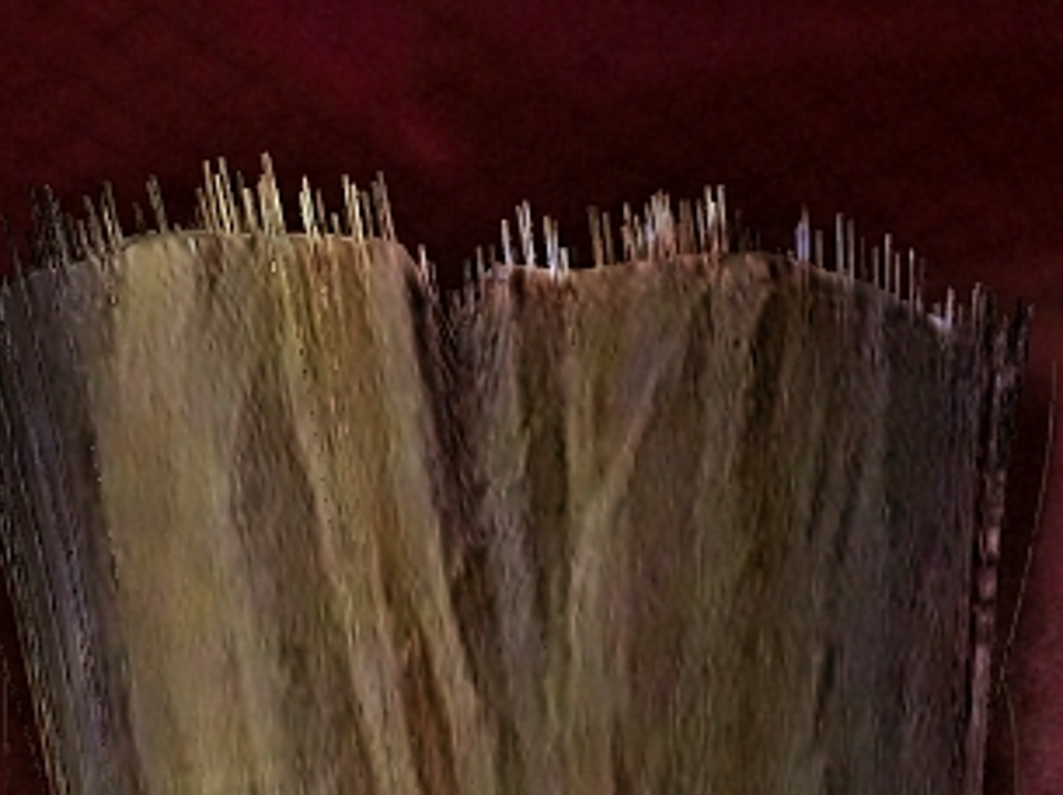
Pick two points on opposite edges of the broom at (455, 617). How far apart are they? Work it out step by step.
Real size ≈ 14.0 cm
Opposite edges: (13, 617), (1016, 617)
Size in the image = 1016 - 13 = 1003 px
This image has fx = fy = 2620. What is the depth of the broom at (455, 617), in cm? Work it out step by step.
Depth = focal length · real size / size in the image = 2620 · 14.0 / 1003 = 36.6 cm
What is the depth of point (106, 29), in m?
0.370
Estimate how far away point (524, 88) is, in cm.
38.1
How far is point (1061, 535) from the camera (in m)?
0.394
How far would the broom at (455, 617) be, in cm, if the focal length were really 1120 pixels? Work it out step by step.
Depth = focal length · real size / size in the image = 1120 · 14.0 / 1003 = 15.6 cm
